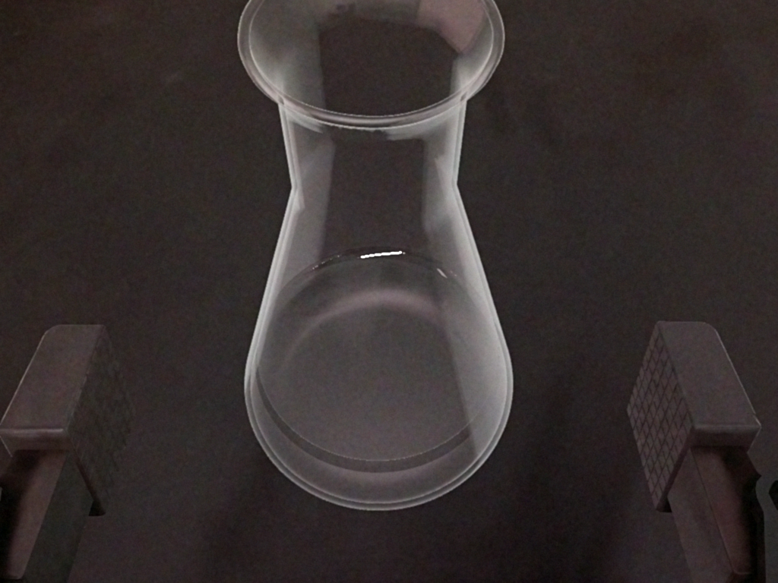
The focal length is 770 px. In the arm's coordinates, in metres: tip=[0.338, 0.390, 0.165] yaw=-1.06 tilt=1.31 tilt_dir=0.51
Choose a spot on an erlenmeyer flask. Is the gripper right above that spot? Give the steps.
Erlenmeyer flask: at (381, 233)
Spot straight below the gripper: below the picture
Error right in the picture ≈ -0.001 m
Error up in the picture ≈ 0.045 m
Picture right, in the arm's axes = (cos(yaw), sin(yaw)) = (cos(-1.06), sin(-1.06)) = (0.489, -0.872)
Picture up, in the arm's axes = (-sin(yaw), cos(yaw)) = (0.872, 0.489)
Move = error right × picture right + error up × picture up = -0.001 × (0.489, -0.872) + 0.045 × (0.872, 0.489) = (0.039, 0.023) m
Target = tip + move = (0.338, 0.390) + (0.039, 0.023) = (0.377, 0.413) m
Length of the move = √(0.039² + 0.023²) = 0.045 m
Lined up (within 0.02 m)? 0.045 ≥ 0.02, so no
